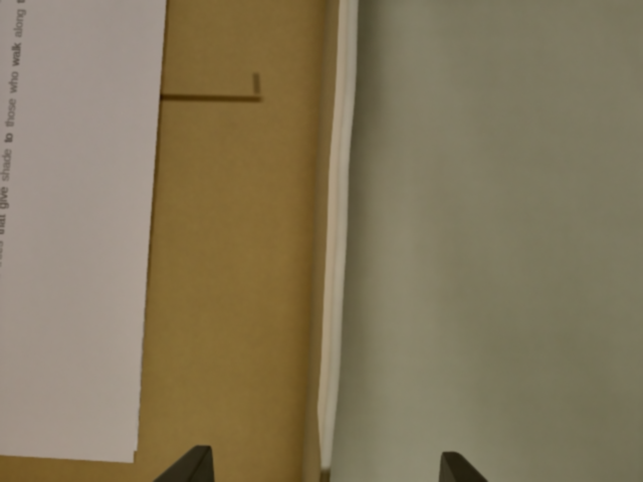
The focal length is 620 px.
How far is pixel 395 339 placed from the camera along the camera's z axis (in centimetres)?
19.6

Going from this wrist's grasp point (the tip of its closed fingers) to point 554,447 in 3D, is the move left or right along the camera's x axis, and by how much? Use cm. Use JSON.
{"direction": "right", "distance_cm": 7.2}

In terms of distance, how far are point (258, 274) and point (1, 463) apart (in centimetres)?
9.6

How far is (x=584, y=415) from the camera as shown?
0.192m

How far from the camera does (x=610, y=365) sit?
0.193 meters

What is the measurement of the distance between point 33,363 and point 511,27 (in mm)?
186

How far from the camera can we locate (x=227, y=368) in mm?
187

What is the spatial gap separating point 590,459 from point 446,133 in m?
0.112

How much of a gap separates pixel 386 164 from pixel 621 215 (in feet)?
0.252

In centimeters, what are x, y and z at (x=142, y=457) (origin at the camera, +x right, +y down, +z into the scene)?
(-5.4, 6.5, 18.6)

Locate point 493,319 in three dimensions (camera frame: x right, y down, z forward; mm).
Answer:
(55, 25, 195)

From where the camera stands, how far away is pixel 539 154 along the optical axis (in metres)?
0.199

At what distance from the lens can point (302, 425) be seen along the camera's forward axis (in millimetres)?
186

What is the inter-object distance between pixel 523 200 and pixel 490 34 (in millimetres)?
56

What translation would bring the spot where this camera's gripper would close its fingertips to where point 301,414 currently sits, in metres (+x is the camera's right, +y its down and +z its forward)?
(-0.007, 0.010, 0.076)

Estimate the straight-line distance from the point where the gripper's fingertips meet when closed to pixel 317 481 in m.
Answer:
0.057

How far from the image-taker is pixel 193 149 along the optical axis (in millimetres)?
194

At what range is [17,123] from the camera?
19.4cm

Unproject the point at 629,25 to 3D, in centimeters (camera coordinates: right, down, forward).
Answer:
(10.1, -7.1, 20.2)

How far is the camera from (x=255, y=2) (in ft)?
0.645

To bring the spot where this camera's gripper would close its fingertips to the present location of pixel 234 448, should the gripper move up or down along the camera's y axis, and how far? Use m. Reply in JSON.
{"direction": "down", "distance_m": 0.021}
